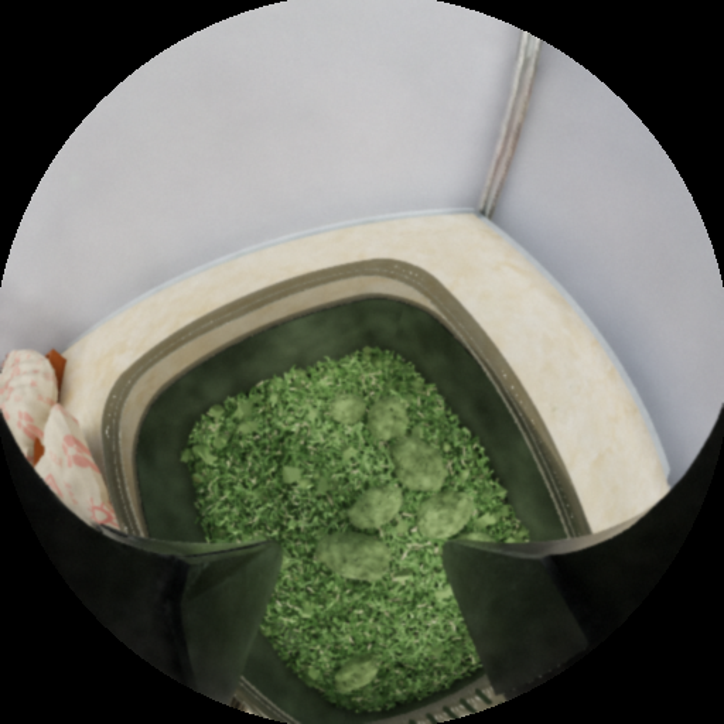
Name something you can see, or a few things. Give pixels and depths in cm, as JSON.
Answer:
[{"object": "green cat litter", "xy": [307, 468], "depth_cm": 17.6}, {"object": "litter box", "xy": [369, 314], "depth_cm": 20.1}]

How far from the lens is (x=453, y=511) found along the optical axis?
14.9 centimetres

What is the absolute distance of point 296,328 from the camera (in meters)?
0.186

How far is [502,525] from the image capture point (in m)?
0.148

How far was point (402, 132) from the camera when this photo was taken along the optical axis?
0.896 feet

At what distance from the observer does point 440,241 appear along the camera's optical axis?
1.135ft

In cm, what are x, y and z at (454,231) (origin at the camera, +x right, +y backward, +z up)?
(15.4, -36.6, 21.8)

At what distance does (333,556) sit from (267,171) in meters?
0.423

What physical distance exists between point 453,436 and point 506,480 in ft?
0.190

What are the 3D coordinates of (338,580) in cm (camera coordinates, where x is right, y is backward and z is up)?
(-1.7, -13.4, -15.6)

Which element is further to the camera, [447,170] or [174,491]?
[447,170]

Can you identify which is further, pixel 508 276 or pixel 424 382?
pixel 508 276

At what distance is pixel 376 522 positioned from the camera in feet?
0.480

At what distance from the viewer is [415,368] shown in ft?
0.727

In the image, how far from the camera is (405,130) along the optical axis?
0.892 ft

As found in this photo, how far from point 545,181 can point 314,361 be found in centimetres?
51.0

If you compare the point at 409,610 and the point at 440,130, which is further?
the point at 440,130

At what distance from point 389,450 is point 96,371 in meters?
0.399
